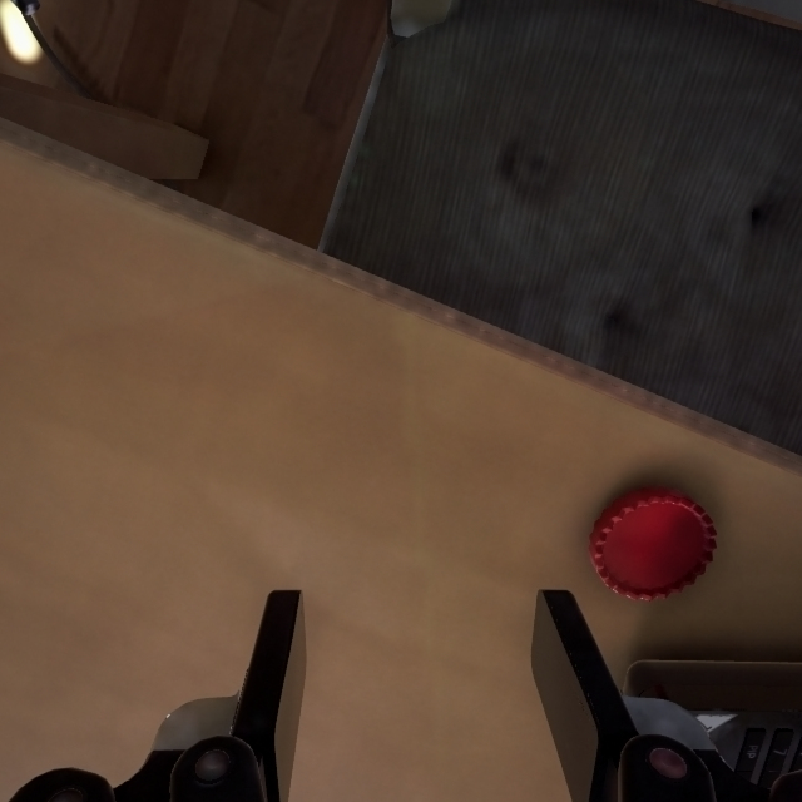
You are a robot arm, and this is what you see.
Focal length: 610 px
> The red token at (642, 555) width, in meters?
0.032 m
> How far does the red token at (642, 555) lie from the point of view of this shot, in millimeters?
165 mm
